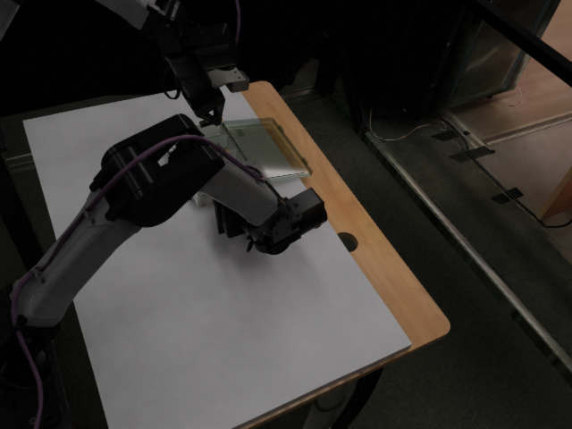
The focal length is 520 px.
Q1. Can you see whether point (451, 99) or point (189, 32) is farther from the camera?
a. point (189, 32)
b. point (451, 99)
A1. b

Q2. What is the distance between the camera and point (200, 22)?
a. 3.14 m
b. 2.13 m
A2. b

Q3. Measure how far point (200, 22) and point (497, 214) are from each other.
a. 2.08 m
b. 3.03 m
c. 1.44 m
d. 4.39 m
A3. c

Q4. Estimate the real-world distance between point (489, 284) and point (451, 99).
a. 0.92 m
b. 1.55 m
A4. a

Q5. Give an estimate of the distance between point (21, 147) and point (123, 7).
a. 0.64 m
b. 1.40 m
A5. b

